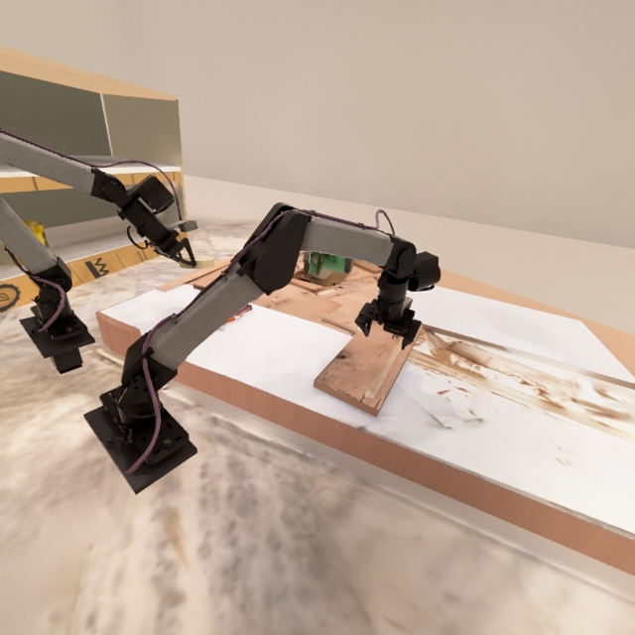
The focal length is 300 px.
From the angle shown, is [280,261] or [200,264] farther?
[200,264]

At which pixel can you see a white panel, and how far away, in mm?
(532, 325), 1109 mm

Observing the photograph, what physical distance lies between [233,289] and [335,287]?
0.836 m

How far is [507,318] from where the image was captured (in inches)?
44.83

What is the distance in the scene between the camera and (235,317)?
3.069 feet

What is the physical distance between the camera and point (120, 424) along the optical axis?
1.690 feet

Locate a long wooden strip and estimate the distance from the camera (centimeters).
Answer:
[372,386], 68.6 centimeters

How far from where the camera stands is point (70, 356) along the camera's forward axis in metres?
0.807

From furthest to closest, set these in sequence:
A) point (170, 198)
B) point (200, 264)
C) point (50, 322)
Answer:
point (200, 264) > point (170, 198) > point (50, 322)

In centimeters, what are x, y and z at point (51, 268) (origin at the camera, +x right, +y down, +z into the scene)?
(-61.5, -11.3, 69.6)

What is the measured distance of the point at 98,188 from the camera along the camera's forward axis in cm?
68.1

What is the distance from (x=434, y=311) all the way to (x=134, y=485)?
1017 millimetres

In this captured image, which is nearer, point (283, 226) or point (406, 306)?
point (283, 226)

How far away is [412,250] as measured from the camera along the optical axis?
0.553 metres

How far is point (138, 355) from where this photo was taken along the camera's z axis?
1.509 feet

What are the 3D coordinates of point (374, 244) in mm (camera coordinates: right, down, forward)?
(100, -127, 527)

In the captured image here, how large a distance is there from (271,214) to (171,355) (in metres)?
0.274

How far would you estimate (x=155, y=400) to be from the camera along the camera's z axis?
17.04 inches

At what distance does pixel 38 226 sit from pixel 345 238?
1.248 meters
